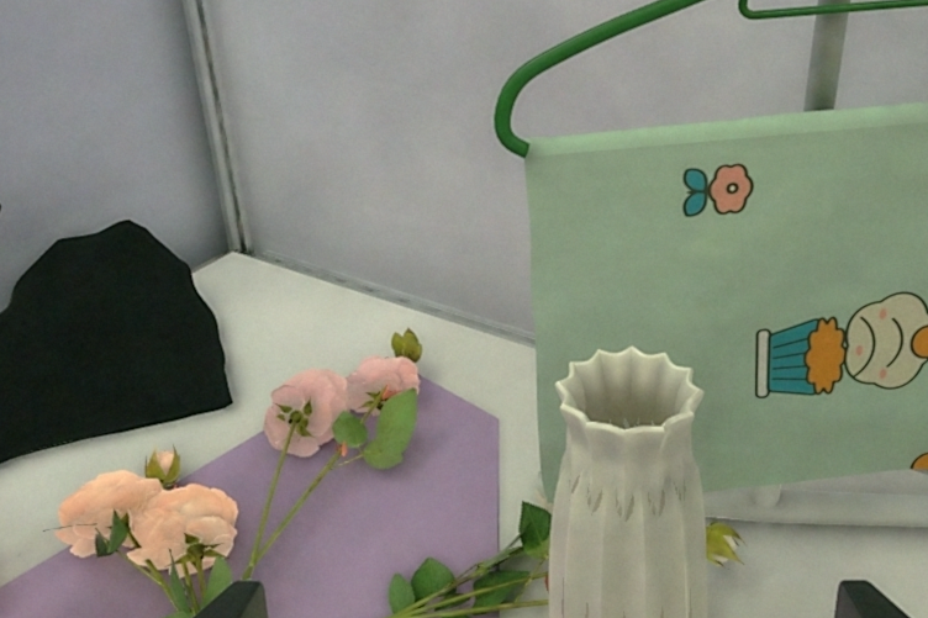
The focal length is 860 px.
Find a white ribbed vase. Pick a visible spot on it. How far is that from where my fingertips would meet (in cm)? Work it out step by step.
Where the fingertips would meet: pixel (551, 607), depth ≈ 13.0 cm
White ribbed vase: pixel (648, 566), depth ≈ 41.2 cm
Ahead = object depth − fingertip depth = 41.2 − 13.0 = 28.2 cm
Right of the fingertips ≈ 4.6 cm
Down from the fingertips ≈ 11.5 cm
Distance = √(ahead² + right² + down²) = √(28.2² + 4.6² + 11.5²) = 30.8 cm
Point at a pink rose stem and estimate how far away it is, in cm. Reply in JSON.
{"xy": [317, 418], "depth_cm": 71.7}
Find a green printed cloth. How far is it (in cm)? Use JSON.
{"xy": [842, 294], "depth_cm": 51.5}
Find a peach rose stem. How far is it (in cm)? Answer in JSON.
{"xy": [201, 519], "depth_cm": 59.4}
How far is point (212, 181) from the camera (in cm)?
104.4
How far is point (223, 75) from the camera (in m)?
1.024
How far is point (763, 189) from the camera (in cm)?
48.4
